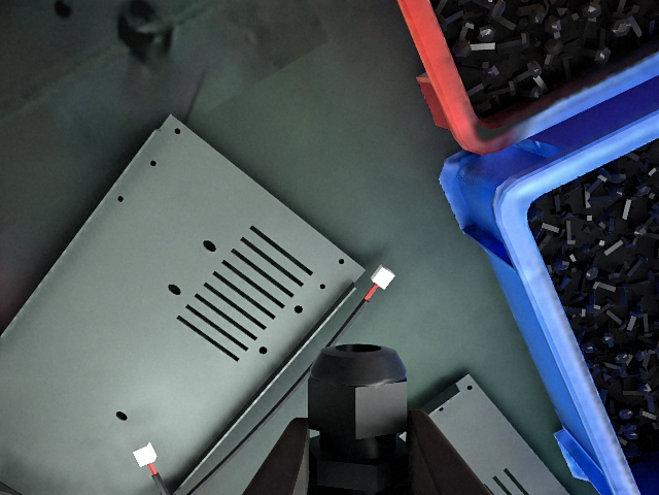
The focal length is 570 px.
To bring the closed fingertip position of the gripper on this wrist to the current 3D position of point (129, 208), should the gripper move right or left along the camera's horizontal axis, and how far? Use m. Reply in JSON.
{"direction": "left", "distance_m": 0.095}

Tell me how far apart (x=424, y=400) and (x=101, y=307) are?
16.5 centimetres

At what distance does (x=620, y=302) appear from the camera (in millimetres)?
271

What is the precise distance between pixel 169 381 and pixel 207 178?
101mm

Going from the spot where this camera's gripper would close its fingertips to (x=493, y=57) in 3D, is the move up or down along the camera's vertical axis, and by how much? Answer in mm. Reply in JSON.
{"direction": "up", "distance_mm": 108}

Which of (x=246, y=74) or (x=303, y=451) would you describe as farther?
(x=246, y=74)

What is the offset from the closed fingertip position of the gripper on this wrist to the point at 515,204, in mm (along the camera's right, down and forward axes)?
(56, -51, 79)

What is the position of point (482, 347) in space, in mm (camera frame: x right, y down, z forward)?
(77, 50, 288)

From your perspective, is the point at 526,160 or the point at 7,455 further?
the point at 7,455

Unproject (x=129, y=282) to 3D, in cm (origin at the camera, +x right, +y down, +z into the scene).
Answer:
(-9.2, 1.6, 26.5)

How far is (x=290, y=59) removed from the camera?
248 mm

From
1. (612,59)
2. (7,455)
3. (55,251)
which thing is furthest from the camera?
(7,455)

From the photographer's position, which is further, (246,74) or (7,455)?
(7,455)

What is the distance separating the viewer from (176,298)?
0.27 m

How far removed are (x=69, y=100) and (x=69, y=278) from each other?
8.0 cm

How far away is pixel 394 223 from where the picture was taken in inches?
10.60

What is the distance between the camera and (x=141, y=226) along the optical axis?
0.26 m

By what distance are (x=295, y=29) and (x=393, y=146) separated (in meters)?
0.07

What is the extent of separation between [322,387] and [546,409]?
0.23 meters

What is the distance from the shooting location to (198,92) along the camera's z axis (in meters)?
0.25

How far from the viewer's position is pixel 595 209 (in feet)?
0.83

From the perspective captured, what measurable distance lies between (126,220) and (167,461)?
0.410 feet

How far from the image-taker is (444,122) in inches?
10.08

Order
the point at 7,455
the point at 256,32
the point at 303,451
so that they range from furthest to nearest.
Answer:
the point at 7,455
the point at 256,32
the point at 303,451

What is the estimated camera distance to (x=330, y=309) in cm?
27.0

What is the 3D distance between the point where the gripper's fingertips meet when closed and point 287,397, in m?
0.17

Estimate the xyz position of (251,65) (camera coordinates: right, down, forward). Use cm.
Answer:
(-3.4, -7.9, 24.8)
